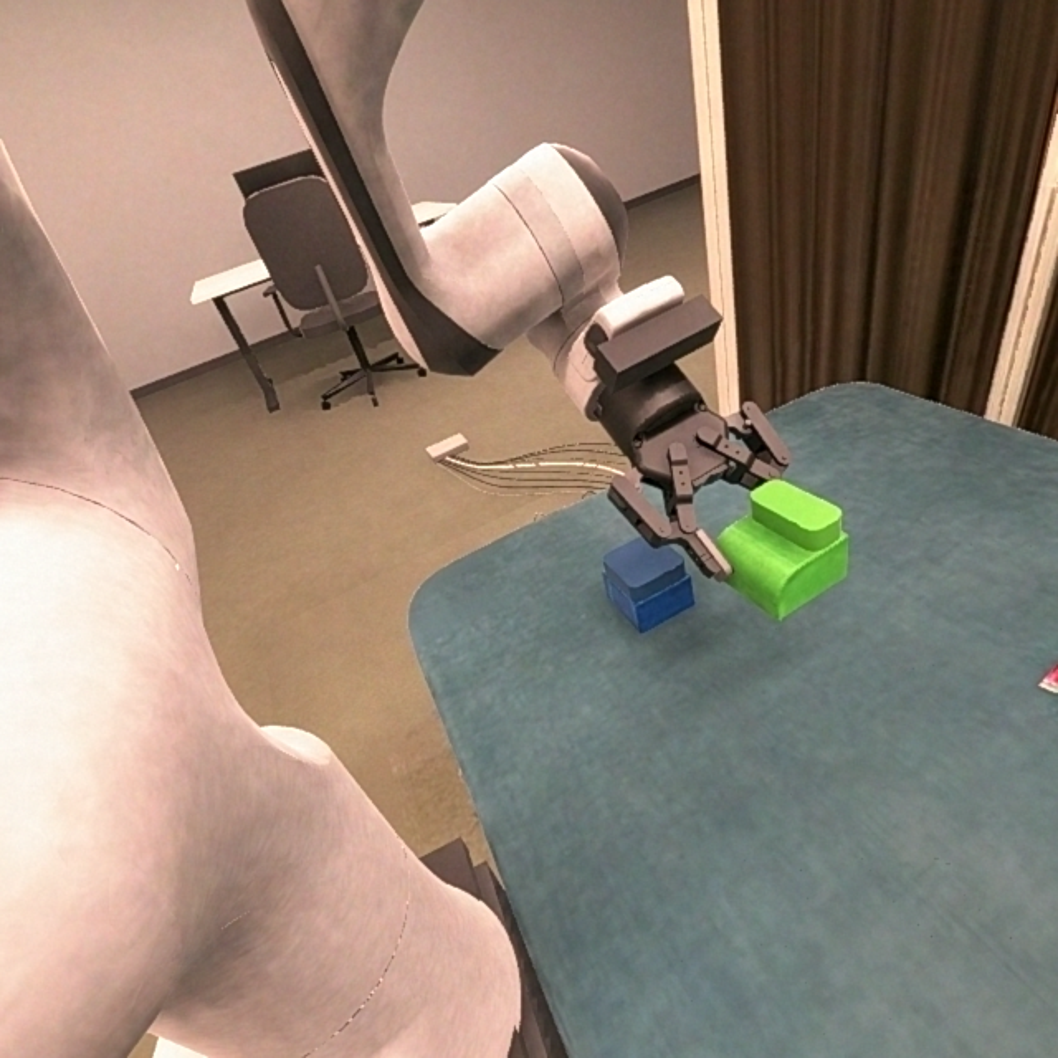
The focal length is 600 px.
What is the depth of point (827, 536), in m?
0.38
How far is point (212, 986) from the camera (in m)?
0.19
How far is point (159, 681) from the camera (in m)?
0.13
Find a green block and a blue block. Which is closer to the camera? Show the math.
Green block: pixel (762, 557), depth ≈ 40.0 cm
Blue block: pixel (643, 577), depth ≈ 54.6 cm
Depths: 40.0 < 54.6
Answer: green block
